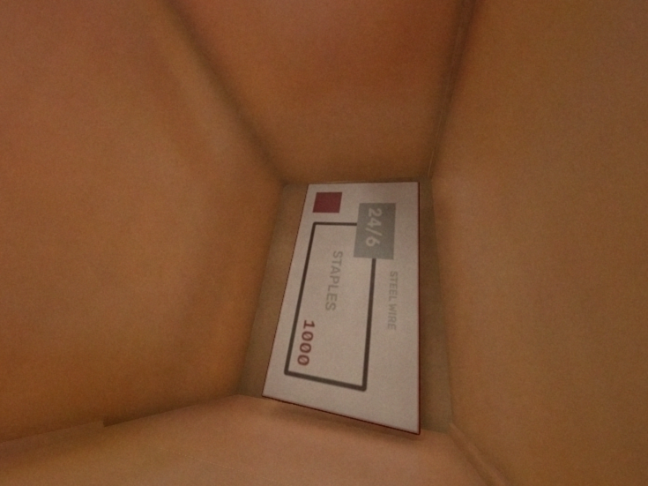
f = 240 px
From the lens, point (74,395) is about 36 millimeters away.
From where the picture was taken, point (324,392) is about 58 millimeters away.
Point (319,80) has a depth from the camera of 63 millimeters.
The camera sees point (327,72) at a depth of 61 millimeters.
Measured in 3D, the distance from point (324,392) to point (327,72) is 79 millimeters.
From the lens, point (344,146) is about 83 millimeters away.
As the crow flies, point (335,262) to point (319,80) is 49 millimeters.
